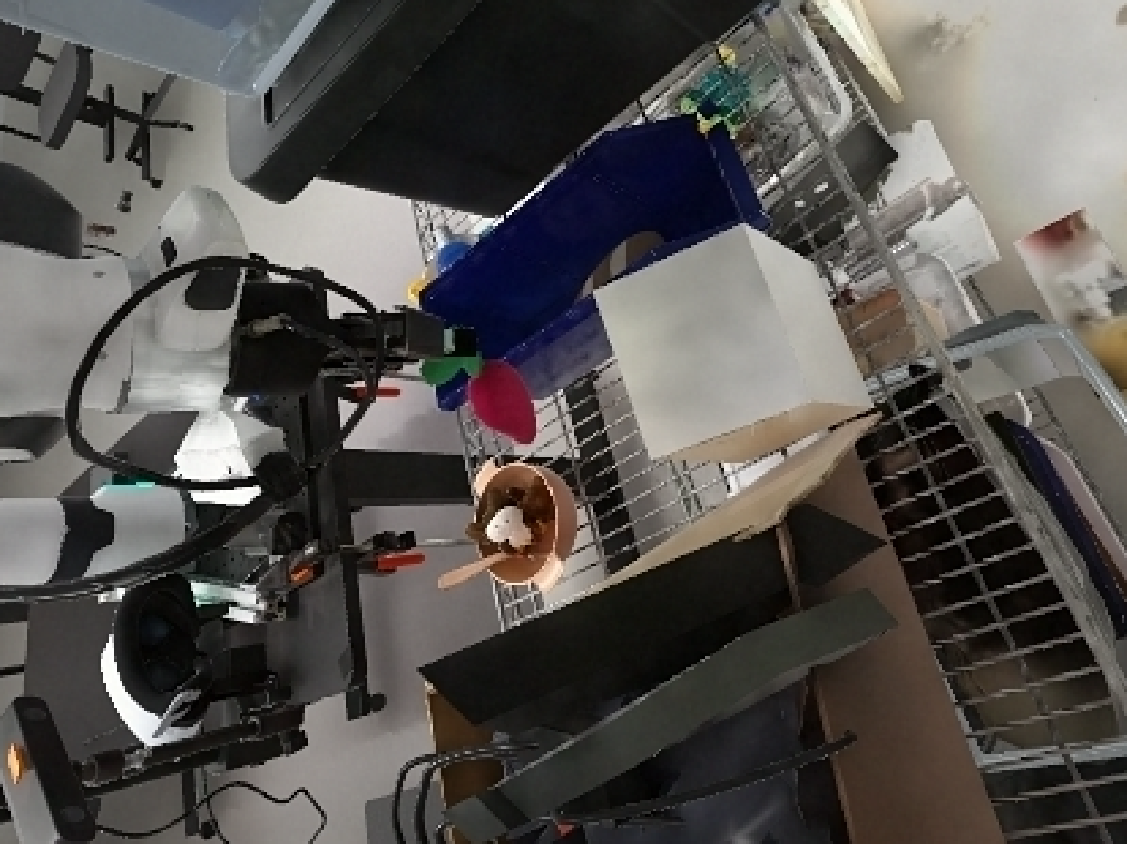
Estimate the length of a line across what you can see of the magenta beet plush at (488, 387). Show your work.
True size ≈ 4.8 cm
Opposite edges: (473, 408), (507, 362)
Size in pixels = √((507 − 473)² + (408 − 362)²) = 57 px
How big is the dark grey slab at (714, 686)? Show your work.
True size ≈ 24.5 cm
Opposite edges: (455, 827), (879, 598)
Size in pixels = √((879 − 455)² + (827 − 598)²) = 482 px
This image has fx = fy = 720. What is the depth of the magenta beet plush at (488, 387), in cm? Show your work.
Distance = focal length × true size ÷ size in pixels = 720 × 4.8 ÷ 57 = 60.6 cm
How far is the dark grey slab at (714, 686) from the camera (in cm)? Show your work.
Distance = focal length × true size ÷ size in pixels = 720 × 24.5 ÷ 482 = 36.6 cm
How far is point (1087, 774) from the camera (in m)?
0.738
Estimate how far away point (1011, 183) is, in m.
1.249
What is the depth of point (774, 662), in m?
0.352
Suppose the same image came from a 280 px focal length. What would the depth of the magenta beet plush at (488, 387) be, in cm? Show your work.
Distance = focal length × true size ÷ size in pixels = 280 × 4.8 ÷ 57 = 23.6 cm
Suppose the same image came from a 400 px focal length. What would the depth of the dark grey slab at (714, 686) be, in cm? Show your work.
Distance = focal length × true size ÷ size in pixels = 400 × 24.5 ÷ 482 = 20.3 cm
